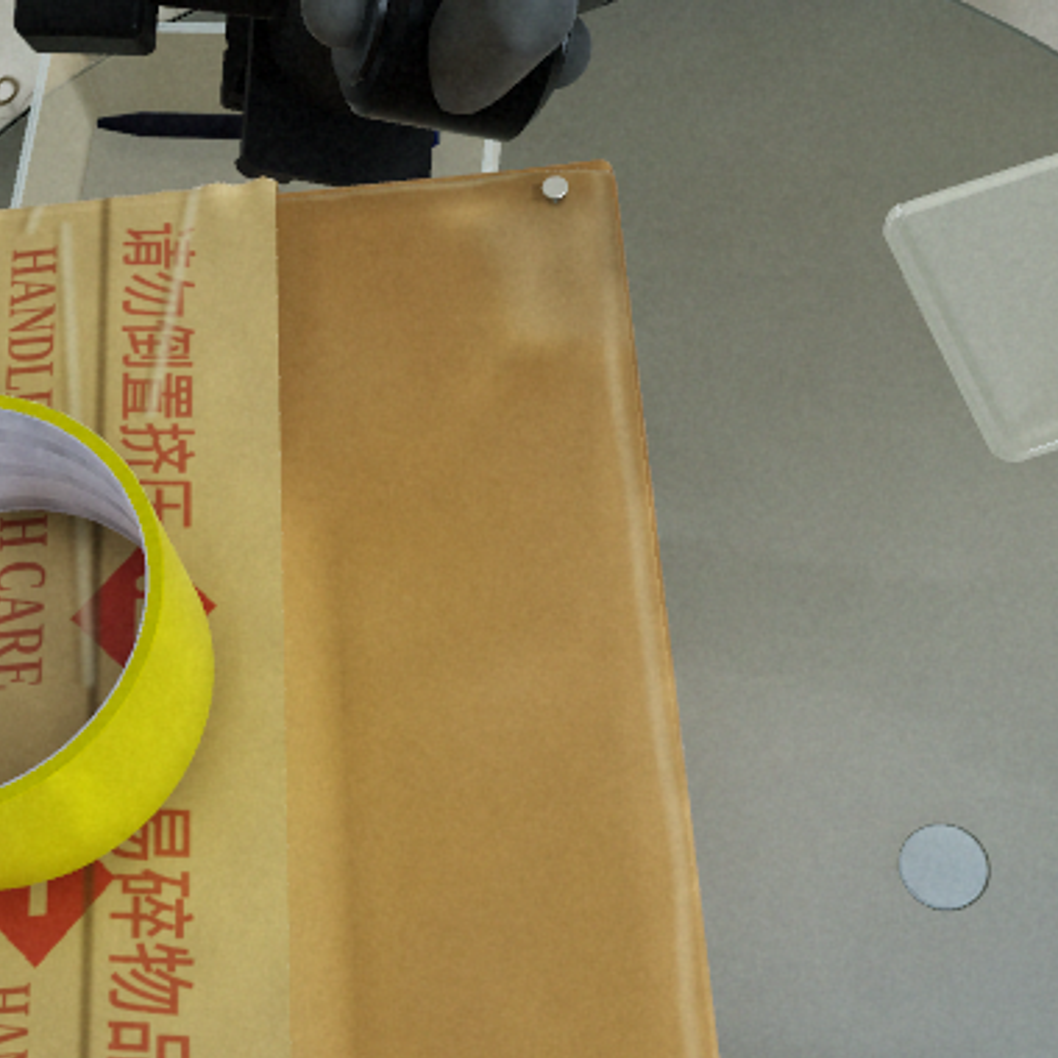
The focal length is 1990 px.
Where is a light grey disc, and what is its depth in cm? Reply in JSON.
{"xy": [948, 875], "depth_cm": 63.9}
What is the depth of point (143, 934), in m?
0.376
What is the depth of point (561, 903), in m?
0.372
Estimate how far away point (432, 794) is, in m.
0.383
